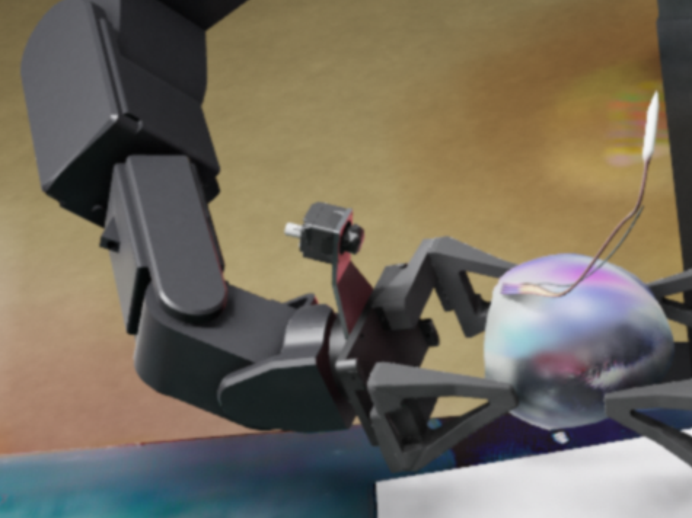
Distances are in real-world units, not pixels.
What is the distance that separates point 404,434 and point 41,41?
44.2 cm

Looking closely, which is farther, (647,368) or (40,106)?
(40,106)

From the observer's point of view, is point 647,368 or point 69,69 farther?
point 69,69

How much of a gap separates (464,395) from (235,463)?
319 mm

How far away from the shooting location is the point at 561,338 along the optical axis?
2.689 feet

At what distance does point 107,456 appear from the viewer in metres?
1.15

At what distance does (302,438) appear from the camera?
112.1 cm

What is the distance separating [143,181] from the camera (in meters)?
1.00

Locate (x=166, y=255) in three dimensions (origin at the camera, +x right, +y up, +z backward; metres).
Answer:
(-0.112, 0.002, -0.957)

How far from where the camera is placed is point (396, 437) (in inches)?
33.77

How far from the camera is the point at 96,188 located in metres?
1.04

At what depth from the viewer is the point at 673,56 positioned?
1.28 metres

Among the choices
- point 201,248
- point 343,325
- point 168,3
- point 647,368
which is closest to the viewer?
point 647,368

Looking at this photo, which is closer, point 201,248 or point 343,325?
point 343,325

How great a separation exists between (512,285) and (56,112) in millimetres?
385

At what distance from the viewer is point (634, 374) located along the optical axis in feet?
2.69

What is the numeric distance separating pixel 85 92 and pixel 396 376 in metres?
0.34

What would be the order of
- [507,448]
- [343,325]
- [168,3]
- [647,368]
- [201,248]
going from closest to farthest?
[647,368] < [343,325] < [201,248] < [507,448] < [168,3]

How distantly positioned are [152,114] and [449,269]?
0.800ft

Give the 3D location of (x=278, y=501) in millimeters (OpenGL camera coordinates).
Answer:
(-47, -170, -1071)

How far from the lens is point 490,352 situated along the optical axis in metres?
0.85

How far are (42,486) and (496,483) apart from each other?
34.3 centimetres

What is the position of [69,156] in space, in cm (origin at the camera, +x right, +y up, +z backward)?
(-18.4, 6.8, -102.4)
